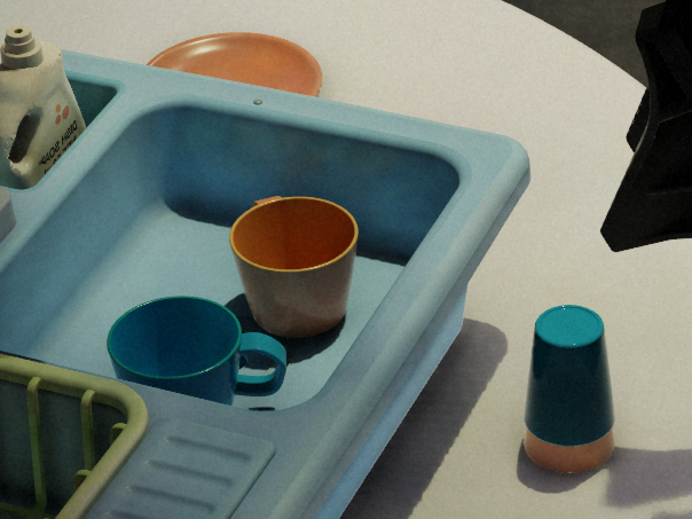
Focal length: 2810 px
From the lens, the teal cup at (x=574, y=376) is about 122 centimeters away.
The straight-line distance between the yellow green dish rack at (x=124, y=447) and the teal cup at (x=574, y=376) is 22 centimeters.
The camera sees the yellow green dish rack at (x=124, y=447) at a depth of 111 centimeters.
The camera's distance to the blue cup at (x=213, y=347) comes out to 124 centimeters.
Point (x=140, y=388) lies at roughly 115 centimeters from the camera.
